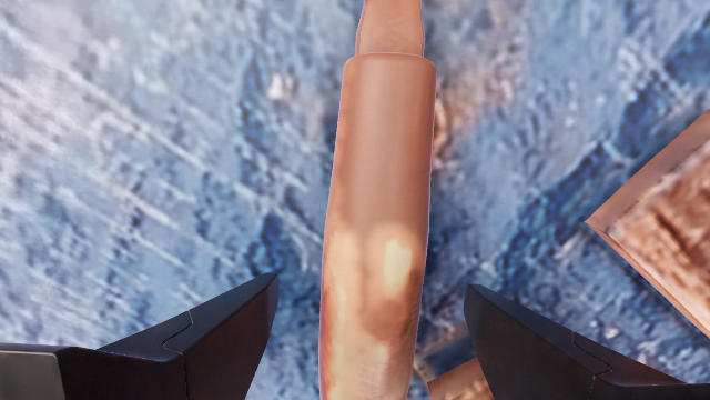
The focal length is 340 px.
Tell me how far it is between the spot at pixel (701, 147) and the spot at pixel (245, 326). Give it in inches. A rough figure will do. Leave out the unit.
6
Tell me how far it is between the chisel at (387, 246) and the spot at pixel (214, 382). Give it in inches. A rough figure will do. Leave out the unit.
2
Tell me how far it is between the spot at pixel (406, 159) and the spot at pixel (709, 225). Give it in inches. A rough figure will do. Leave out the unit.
4
